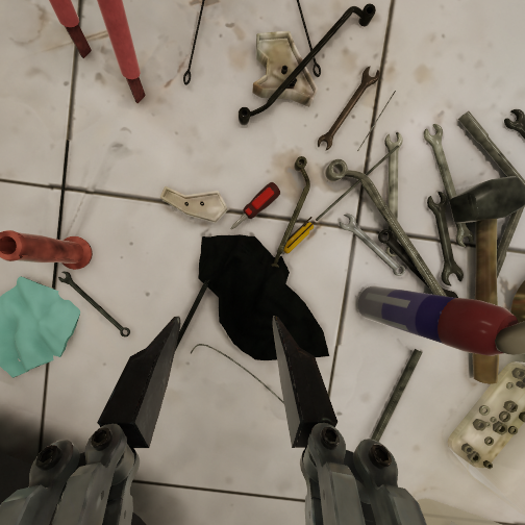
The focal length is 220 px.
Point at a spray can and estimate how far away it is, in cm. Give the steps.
Location: (424, 314)
Edge pixels: (460, 351), (467, 299)
Apparent span = √((467 - 460)² + (351 - 299)²) = 52 px
Actual span ≈ 4.6 cm
Depth = focal length · actual span / apparent span = 220 · 4.6 / 52 = 19.5 cm
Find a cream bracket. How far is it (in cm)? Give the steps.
Location: (209, 209)
Edge pixels: (166, 202), (227, 207)
Apparent span = √((227 - 166)² + (207 - 202)²) = 61 px
Actual span ≈ 7.5 cm
Depth = focal length · actual span / apparent span = 220 · 7.5 / 61 = 27.0 cm
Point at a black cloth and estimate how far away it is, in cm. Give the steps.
Location: (232, 258)
Edge pixels: (219, 321), (286, 284)
Apparent span = √((286 - 219)² + (321 - 284)²) = 77 px
Actual span ≈ 10.0 cm
Depth = focal length · actual span / apparent span = 220 · 10.0 / 77 = 28.6 cm
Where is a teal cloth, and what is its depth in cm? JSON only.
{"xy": [19, 315], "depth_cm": 27.6}
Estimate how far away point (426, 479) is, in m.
0.31
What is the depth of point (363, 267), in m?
0.29
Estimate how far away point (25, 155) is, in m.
0.28
